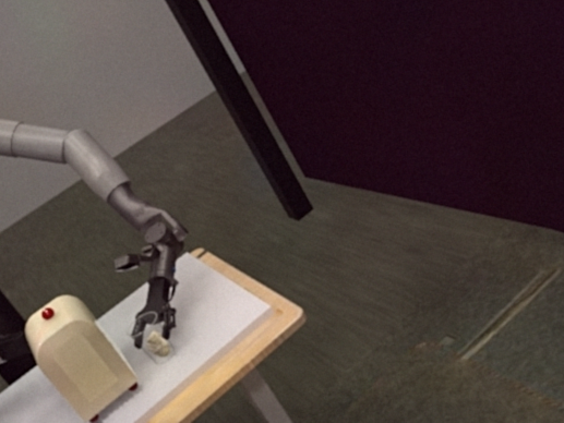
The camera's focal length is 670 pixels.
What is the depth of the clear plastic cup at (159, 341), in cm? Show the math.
Real size ≈ 10.9 cm
Opposite edges: (136, 318), (172, 355)
Apparent size = √((172 - 136)² + (355 - 318)²) = 52 px
Distance = focal length · real size / apparent size = 670 · 10.9 / 52 = 140.4 cm
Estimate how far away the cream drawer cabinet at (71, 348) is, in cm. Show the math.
Real size ≈ 22.9 cm
Opposite edges: (41, 309), (112, 401)
Apparent size = √((112 - 41)² + (401 - 309)²) = 116 px
Distance = focal length · real size / apparent size = 670 · 22.9 / 116 = 132.3 cm
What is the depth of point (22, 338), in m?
1.433
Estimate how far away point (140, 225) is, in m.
1.581
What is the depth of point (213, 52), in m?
2.948
